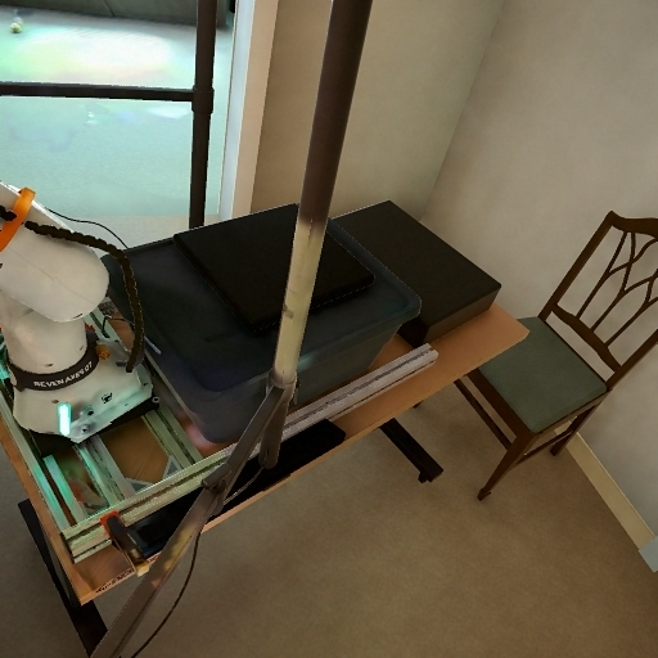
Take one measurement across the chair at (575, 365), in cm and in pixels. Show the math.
Physical size ~ 39.0 cm
Endpoints: (523, 318), (607, 395)
Apparent size = sqrt((607 - 523)**2 + (395 - 318)**2) = 114 px
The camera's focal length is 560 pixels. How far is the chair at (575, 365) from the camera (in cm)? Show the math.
Distance = focal length * physical size / apparent size = 560 * 39.0 / 114 = 191.6 cm
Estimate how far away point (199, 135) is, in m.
1.120
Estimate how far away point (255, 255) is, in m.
1.092
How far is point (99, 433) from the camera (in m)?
0.964
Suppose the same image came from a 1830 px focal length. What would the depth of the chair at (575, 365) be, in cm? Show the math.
Distance = focal length * physical size / apparent size = 1830 * 39.0 / 114 = 626.1 cm
